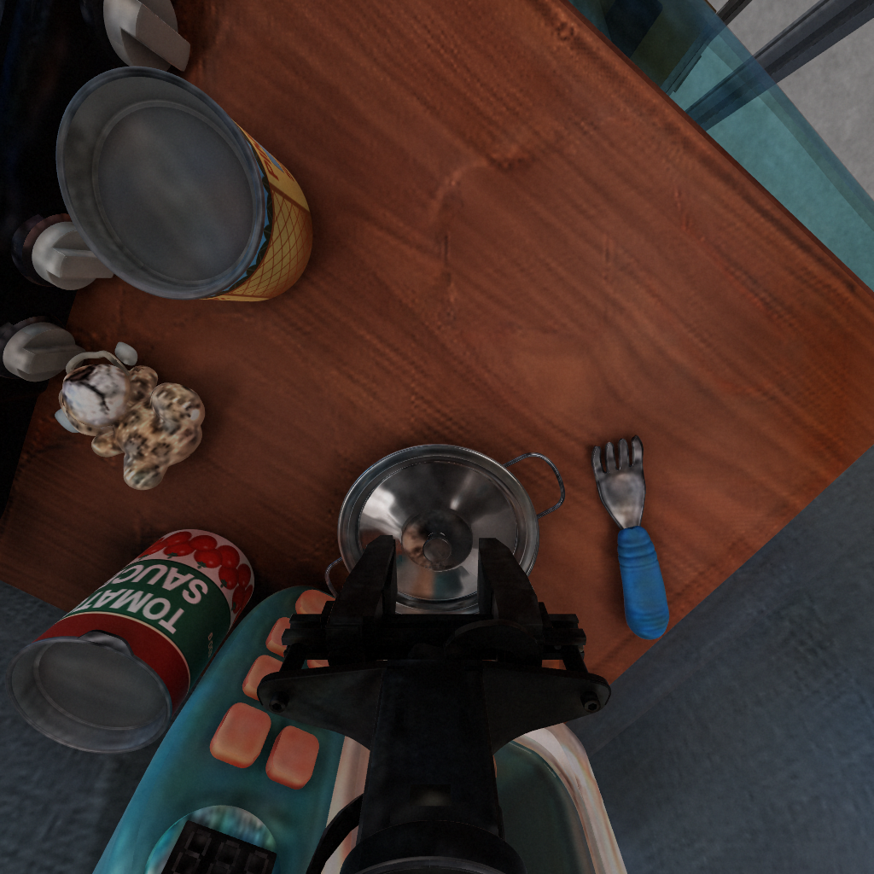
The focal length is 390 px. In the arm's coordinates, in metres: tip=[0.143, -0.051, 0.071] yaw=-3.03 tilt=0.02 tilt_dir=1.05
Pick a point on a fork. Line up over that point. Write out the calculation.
Fork: at (644, 577)
Where the gripper would land: (437, 547)
Offset right in the image ~ 0.116 m
Offset up in the image ~ -0.035 m
Image right, in the arm's axes = (cos(yaw), sin(yaw)) = (cos(-3.03), sin(-3.03)) = (-0.994, -0.111)
Image up, in the arm's axes = (-sin(yaw), cos(yaw)) = (0.111, -0.994)
Move = offset right * image right + offset up * image up = 0.116 * (-0.994, -0.111) + (-0.035) * (0.111, -0.994) = (-0.119, 0.022) m
New position = tip + move = (0.143, -0.051) + (-0.119, 0.022) = (0.024, -0.029) m
Length of the move = sqrt((-0.119)**2 + 0.022**2) = 0.121 m
Lined up to begin with (within 0.02 m)? 0.121 >= 0.02, so no
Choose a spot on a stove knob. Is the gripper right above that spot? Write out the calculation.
Stove knob: at (41, 346)
Where the gripper would land: (437, 547)
Offset right in the image ~ -0.180 m
Offset up in the image ~ 0.091 m
Image right, in the arm's axes = (cos(yaw), sin(yaw)) = (cos(-3.03), sin(-3.03)) = (-0.994, -0.111)
Image up, in the arm's axes = (-sin(yaw), cos(yaw)) = (0.111, -0.994)
Move = offset right * image right + offset up * image up = -0.180 * (-0.994, -0.111) + 0.091 * (0.111, -0.994) = (0.189, -0.070) m
New position = tip + move = (0.143, -0.051) + (0.189, -0.070) = (0.332, -0.121) m
Length of the move = sqrt(0.189**2 + (-0.070)**2) = 0.202 m
Lined up (within 0.02 m)? 0.202 >= 0.02, so no
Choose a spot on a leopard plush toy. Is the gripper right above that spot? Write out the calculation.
Leopard plush toy: at (138, 411)
Where the gripper would land: (437, 547)
Offset right in the image ~ -0.140 m
Offset up in the image ~ 0.060 m
Image right, in the arm's axes = (cos(yaw), sin(yaw)) = (cos(-3.03), sin(-3.03)) = (-0.994, -0.111)
Image up, in the arm's axes = (-sin(yaw), cos(yaw)) = (0.111, -0.994)
Move = offset right * image right + offset up * image up = -0.140 * (-0.994, -0.111) + 0.060 * (0.111, -0.994) = (0.146, -0.044) m
New position = tip + move = (0.143, -0.051) + (0.146, -0.044) = (0.289, -0.095) m
Length of the move = sqrt(0.146**2 + (-0.044)**2) = 0.152 m
Lined up (within 0.02 m)? 0.152 >= 0.02, so no
